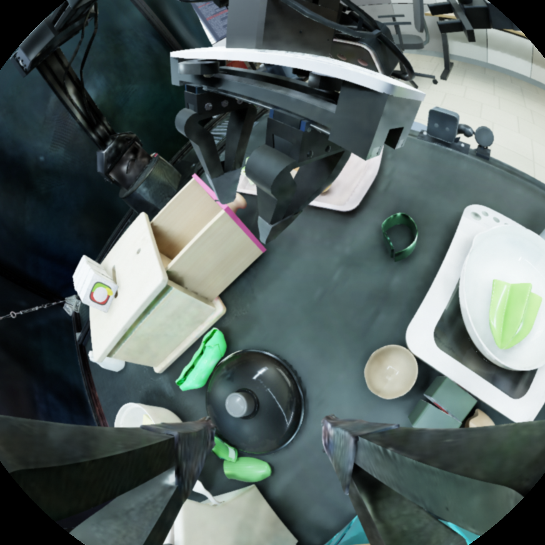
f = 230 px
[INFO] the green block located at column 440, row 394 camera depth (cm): 12.6
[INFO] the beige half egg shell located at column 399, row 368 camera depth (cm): 17.7
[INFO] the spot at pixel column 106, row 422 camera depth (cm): 30.1
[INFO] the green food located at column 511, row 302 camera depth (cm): 10.1
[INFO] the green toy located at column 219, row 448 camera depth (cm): 21.1
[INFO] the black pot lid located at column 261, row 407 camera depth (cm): 20.5
